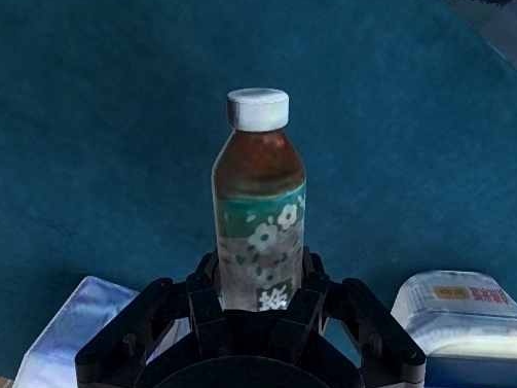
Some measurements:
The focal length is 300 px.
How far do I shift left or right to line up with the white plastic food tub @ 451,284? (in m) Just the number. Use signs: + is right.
0.214
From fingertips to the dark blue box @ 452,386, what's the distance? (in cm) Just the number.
25.1
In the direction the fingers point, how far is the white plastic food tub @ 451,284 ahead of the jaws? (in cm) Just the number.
12.7
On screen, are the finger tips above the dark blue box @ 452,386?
yes
